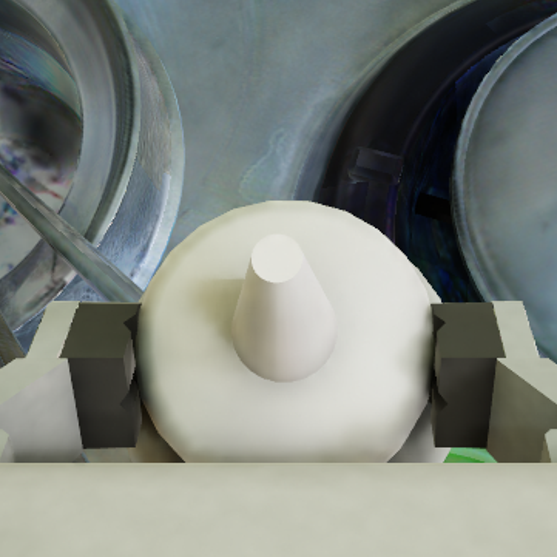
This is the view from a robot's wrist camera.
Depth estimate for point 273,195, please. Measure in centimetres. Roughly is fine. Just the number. 64
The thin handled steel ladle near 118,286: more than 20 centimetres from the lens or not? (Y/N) Y.
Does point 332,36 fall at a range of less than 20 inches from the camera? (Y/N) N.
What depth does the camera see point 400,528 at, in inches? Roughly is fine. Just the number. 4
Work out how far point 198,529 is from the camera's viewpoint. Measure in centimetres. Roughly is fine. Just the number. 11
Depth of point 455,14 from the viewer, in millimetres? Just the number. 639
